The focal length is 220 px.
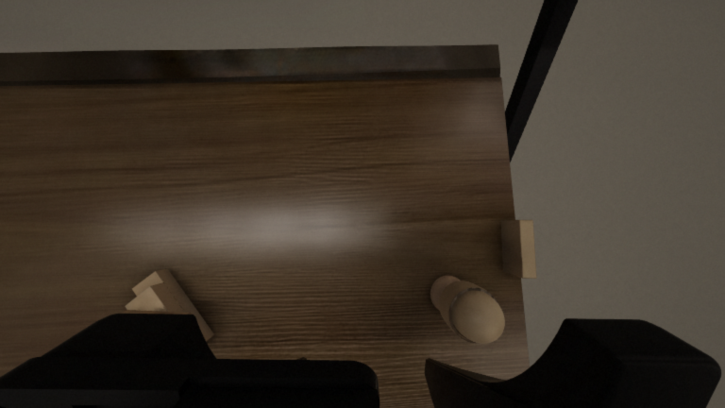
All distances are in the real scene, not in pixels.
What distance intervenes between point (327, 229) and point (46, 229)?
31.2 cm

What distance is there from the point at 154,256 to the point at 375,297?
252 millimetres

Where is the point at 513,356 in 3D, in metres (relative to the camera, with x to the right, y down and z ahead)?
(0.170, 0.172, 0.244)

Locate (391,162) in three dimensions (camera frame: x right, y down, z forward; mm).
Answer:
(35, -49, 260)

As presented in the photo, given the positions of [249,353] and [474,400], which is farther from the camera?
[249,353]

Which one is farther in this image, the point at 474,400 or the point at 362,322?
the point at 362,322

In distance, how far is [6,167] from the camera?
24.7 cm

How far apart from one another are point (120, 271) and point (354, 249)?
0.854ft

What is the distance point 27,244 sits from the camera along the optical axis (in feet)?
0.789

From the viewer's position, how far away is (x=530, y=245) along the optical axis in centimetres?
22.7

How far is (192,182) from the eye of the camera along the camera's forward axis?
25.1 cm

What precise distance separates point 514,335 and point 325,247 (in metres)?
0.237

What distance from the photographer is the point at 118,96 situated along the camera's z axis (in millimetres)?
258

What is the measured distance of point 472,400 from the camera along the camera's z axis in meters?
0.083

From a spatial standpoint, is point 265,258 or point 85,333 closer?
point 85,333

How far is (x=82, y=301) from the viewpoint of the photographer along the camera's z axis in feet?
0.777

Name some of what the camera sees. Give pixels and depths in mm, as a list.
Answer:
- wooden block [524, 237]: 227 mm
- wooden egg cup [449, 291]: 203 mm

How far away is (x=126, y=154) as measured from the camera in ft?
0.827
